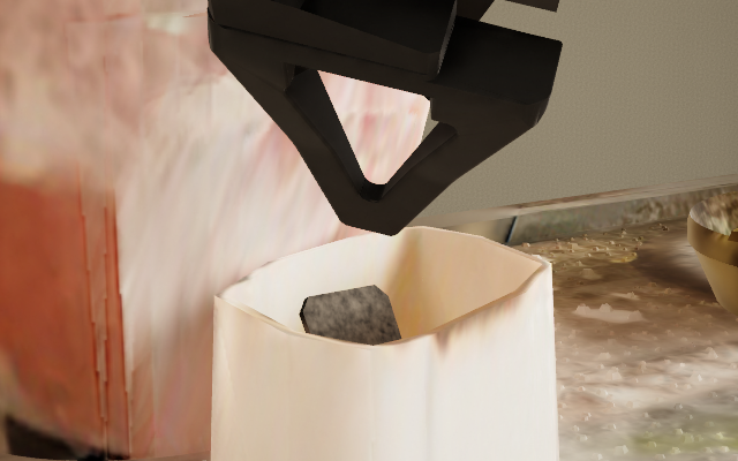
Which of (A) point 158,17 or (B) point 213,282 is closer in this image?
(A) point 158,17

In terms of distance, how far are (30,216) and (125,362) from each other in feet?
0.201

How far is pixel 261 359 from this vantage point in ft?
0.944

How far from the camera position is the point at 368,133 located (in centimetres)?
43.2

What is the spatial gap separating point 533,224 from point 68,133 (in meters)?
0.449

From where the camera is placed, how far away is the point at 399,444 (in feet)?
0.928

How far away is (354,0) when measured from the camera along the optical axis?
23.3cm

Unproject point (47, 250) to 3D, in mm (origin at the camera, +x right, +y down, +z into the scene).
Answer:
(-103, 6, 395)

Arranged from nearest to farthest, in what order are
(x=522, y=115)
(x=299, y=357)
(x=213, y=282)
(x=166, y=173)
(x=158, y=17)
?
(x=522, y=115) → (x=299, y=357) → (x=158, y=17) → (x=166, y=173) → (x=213, y=282)

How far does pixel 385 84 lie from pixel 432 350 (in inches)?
3.04

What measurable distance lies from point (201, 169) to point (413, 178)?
133 mm

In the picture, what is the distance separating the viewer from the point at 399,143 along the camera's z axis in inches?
17.89

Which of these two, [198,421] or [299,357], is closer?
[299,357]

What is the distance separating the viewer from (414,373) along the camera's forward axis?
0.282m

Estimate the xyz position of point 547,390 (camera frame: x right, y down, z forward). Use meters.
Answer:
(0.050, 0.045, 0.346)

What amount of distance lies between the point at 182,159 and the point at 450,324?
0.426ft

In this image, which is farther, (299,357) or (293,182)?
(293,182)

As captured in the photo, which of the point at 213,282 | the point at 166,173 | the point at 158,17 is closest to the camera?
the point at 158,17

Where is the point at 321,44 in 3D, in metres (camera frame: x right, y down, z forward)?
(-0.009, -0.035, 0.230)

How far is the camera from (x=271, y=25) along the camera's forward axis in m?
0.230

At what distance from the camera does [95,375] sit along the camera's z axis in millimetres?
418

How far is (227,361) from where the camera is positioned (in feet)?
0.982
